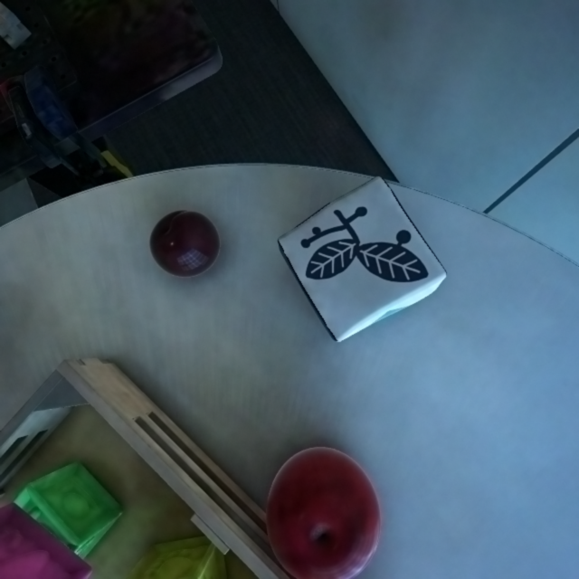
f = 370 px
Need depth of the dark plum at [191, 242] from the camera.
27.2 centimeters
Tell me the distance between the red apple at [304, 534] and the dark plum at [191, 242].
20.1 centimeters
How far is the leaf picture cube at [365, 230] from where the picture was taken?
22.7 centimeters
